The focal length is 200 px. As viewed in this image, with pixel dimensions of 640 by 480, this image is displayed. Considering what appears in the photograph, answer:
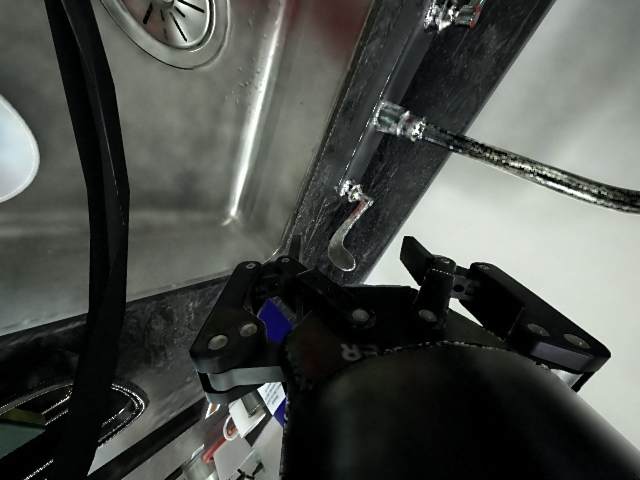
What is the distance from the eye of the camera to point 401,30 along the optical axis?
0.705 feet

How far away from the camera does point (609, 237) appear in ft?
0.687

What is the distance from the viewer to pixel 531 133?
23.4 centimetres

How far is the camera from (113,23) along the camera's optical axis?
186 millimetres

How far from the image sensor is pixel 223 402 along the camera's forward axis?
7.4 centimetres

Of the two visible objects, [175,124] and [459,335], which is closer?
[459,335]

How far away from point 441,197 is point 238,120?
0.319 meters

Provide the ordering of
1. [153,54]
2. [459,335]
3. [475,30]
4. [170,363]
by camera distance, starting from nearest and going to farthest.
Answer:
[459,335]
[153,54]
[475,30]
[170,363]

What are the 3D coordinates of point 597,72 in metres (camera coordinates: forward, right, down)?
(0.201, 0.274, -0.165)

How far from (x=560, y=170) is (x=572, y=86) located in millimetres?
123

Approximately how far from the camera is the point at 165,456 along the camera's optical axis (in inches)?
19.82

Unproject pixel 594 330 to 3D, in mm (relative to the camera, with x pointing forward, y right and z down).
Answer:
(223, 301, 99)

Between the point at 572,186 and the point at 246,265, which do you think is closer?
the point at 246,265

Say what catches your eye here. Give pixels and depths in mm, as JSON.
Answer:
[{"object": "tap spout", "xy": [575, 191], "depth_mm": 168}, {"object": "tap lever handle", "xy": [473, 13], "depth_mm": 193}]

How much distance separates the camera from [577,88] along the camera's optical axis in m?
0.210

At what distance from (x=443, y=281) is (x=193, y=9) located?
1.170 feet

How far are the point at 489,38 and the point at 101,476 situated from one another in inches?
37.49

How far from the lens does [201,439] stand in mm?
631
